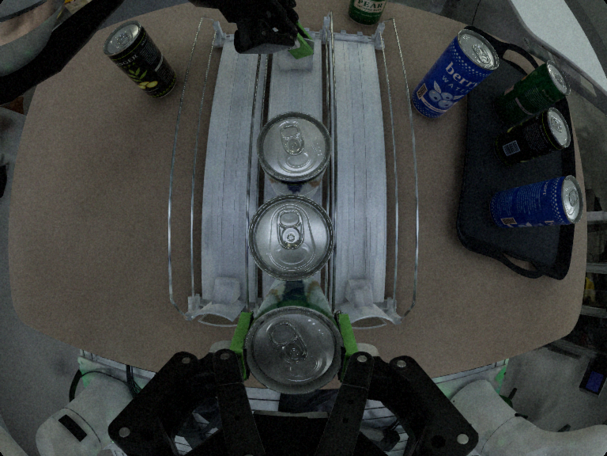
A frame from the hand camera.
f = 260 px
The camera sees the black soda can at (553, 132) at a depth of 19 centimeters.
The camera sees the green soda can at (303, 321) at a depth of 12 centimeters.
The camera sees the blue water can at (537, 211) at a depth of 20 centimeters.
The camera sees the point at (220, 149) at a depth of 29 centimeters.
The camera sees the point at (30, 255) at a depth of 28 centimeters.
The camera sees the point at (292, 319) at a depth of 12 centimeters.
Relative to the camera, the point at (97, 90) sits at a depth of 29 centimeters.
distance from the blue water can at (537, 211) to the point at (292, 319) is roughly 28 centimeters
